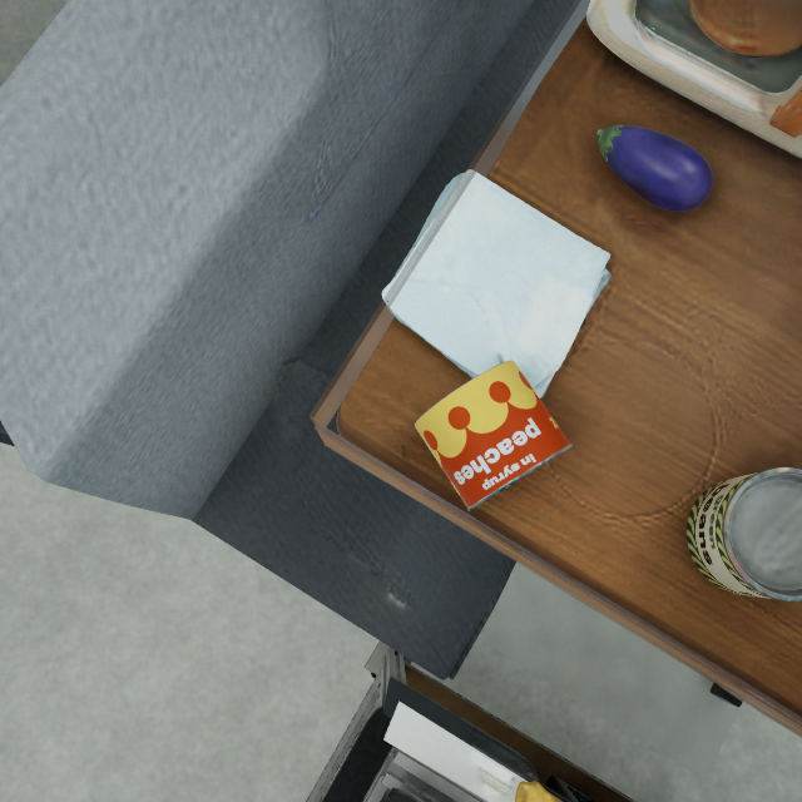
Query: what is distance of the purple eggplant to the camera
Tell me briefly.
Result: Depth: 0.474 m.
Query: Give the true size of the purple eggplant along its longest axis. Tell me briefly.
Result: My estimate is 0.074 m.
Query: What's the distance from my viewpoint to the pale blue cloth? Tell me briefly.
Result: I'd say 0.493 m.
